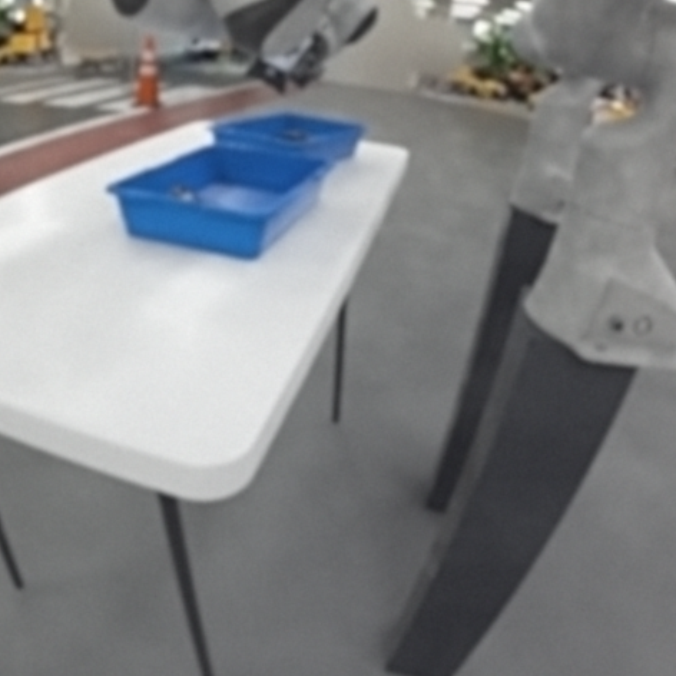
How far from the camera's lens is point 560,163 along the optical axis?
3.130ft

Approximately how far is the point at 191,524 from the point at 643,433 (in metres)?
1.613

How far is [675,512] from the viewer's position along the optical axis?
150.8 cm

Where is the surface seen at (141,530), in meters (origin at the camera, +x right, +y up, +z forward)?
(-0.463, -0.476, 1.220)

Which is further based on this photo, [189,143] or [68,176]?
[189,143]

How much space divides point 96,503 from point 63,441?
1.008 m

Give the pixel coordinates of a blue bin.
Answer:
(215,172)

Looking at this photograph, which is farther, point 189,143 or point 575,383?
point 189,143

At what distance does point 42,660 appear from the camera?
87.2 cm

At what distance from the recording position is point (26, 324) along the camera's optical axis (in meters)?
0.484

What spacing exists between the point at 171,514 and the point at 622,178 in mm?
639

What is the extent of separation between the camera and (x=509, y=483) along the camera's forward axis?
2.282 ft

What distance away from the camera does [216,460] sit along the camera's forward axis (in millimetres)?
378

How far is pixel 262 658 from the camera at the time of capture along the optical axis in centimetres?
100.8

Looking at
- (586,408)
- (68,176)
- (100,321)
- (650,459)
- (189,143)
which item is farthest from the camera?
(650,459)

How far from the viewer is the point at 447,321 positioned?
2.345 m

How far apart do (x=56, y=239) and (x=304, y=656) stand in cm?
93.8

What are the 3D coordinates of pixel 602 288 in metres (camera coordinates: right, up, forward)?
(0.281, 0.047, 0.538)
